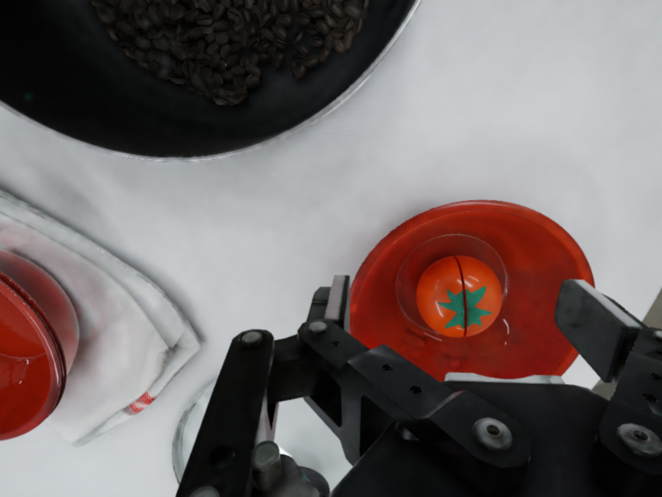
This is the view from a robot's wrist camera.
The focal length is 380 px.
Operator: From where this photo was taken, how far away is the black cooking pot at pixel (60, 57)? Give it in inches. A rough figure will do.
Robot: 9 inches
Operator: The stacked red bowl at pixel (55, 308) is how far from the camera? Give it in inches. A rough figure will do.
Robot: 11 inches
Operator: What's the straight distance from the black cooking pot at pixel (60, 57) over to the stacked red bowl at pixel (55, 308)? Give it in inches. A rough figure will do.
Robot: 7 inches
Operator: Give an estimate of the distance between the point at (29, 90) and the point at (26, 117). Give it in inches. A rough figure will do.
Robot: 1 inch
Operator: Distance of the point at (263, 239) from the lens? Give it in inches. A rough figure will do.
Robot: 12 inches
Operator: what depth is the point at (26, 117) at
Give it in inches. A rough figure will do.
Robot: 7 inches
Operator: Please compute the straight-line distance between the point at (597, 226) and the point at (81, 21). Give it in inches. A rough figure will do.
Robot: 15 inches
